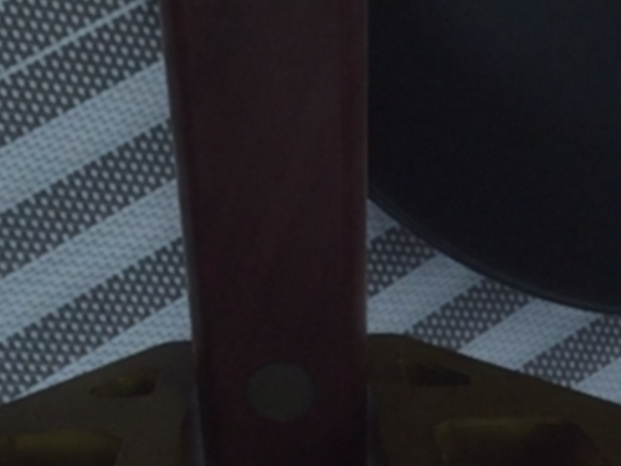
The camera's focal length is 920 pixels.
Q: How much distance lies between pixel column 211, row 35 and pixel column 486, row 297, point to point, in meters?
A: Approximately 0.156m
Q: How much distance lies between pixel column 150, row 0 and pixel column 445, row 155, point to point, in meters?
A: Approximately 0.065m
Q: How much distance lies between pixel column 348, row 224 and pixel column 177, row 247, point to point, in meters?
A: Approximately 0.122m
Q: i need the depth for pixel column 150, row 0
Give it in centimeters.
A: Approximately 17.6cm
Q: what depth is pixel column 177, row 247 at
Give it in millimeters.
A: Approximately 187mm
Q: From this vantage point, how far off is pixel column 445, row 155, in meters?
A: Approximately 0.179m
